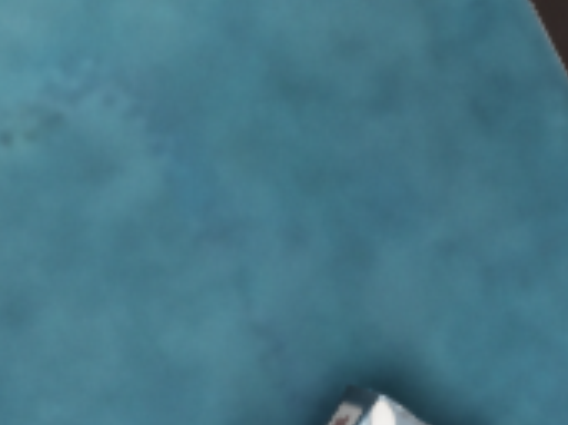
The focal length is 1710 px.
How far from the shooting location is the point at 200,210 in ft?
1.153

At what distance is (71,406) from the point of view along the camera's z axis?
1.127ft

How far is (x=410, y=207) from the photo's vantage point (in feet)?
1.198

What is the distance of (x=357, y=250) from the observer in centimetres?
36.2

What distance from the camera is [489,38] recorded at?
0.370m

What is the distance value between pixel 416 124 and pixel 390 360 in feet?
0.164

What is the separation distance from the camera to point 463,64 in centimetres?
36.8

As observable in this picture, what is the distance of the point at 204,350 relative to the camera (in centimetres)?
35.2

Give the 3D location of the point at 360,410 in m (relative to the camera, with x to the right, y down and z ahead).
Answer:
(0.015, 0.040, 0.346)

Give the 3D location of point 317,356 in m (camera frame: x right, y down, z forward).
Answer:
(0.007, 0.030, 0.359)

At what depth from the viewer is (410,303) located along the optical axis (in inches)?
14.39

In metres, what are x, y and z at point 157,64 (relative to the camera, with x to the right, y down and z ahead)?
(-0.026, -0.030, 0.348)

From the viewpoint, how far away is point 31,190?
0.341 meters
